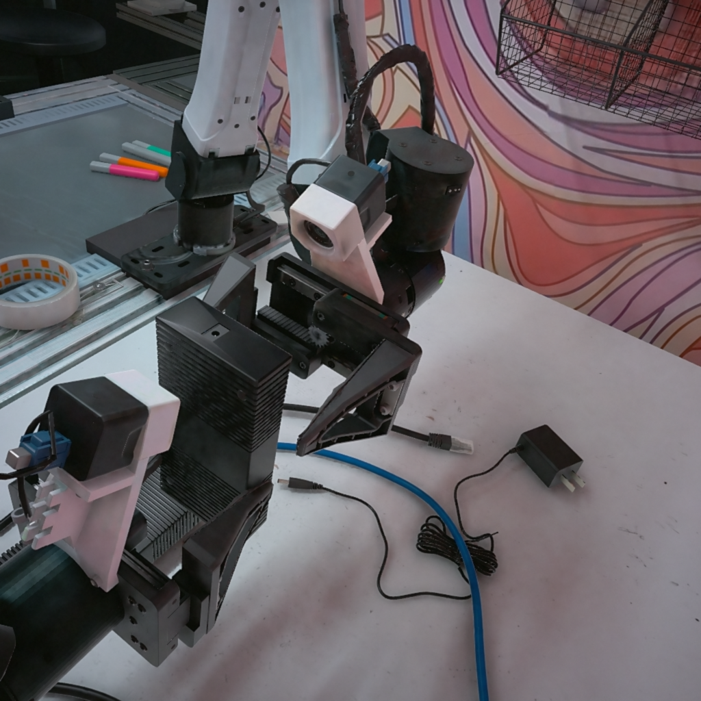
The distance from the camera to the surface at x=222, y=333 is 31 centimeters.
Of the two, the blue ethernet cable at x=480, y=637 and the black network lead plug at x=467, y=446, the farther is the black network lead plug.
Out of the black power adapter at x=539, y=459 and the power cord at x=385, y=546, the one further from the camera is the black power adapter.
